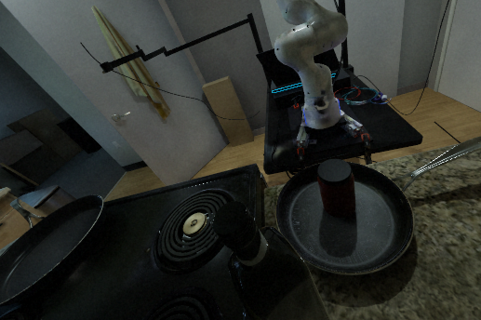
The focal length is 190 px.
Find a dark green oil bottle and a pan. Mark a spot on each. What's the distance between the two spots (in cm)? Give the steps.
Dark green oil bottle: pixel (300, 307), depth: about 21.1 cm
Pan: pixel (380, 206), depth: about 42.9 cm
Offset across the image: about 22.8 cm
Depth offset = 42.9 - 21.1 = 21.8 cm
Distance = sqrt(offset across the image^2 + depth offset^2) = sqrt(22.8^2 + 21.8^2) = 31.5 cm
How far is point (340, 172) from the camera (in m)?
0.383
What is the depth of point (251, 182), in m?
0.540
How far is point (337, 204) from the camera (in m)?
0.405
